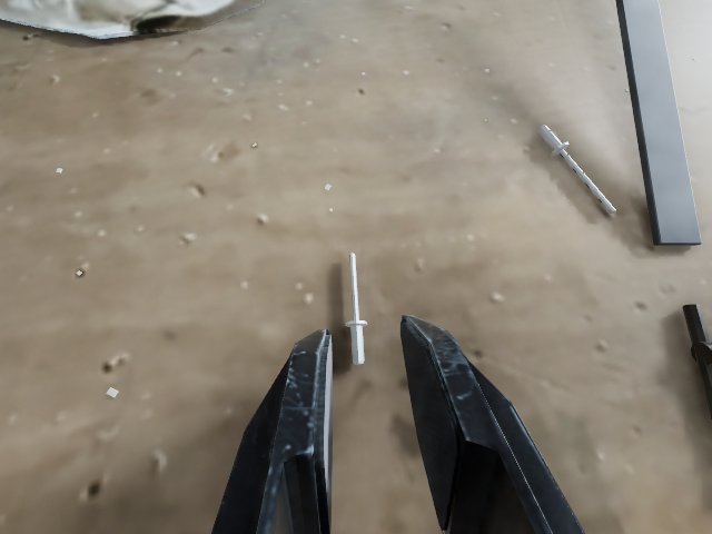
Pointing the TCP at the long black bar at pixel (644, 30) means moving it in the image up.
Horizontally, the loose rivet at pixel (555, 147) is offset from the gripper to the right.
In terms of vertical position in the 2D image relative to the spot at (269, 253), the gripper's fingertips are further down.
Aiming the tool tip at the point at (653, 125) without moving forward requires 123 mm right and 60 mm up.
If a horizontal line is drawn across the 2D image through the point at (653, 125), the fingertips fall below it.
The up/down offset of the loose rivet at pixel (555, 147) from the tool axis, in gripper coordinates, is 51 mm up.
